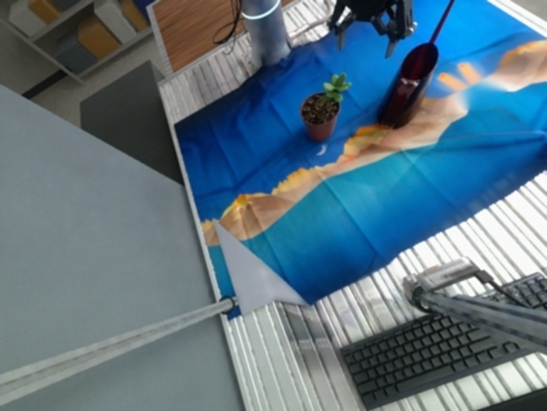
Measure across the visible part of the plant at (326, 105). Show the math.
Physical size ≈ 10.4 cm
Edges: (306, 98), (339, 110)
Size in the image = √((339 − 306)² + (110 − 98)²) = 35 px
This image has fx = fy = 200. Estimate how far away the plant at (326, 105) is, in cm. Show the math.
Depth = focal length × physical size / size in the image = 200 × 10.4 / 35 = 59.4 cm
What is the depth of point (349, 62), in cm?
69.0
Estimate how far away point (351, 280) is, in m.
0.50
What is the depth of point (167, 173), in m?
0.83
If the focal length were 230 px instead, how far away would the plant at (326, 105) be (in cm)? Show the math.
Depth = focal length × physical size / size in the image = 230 × 10.4 / 35 = 68.3 cm
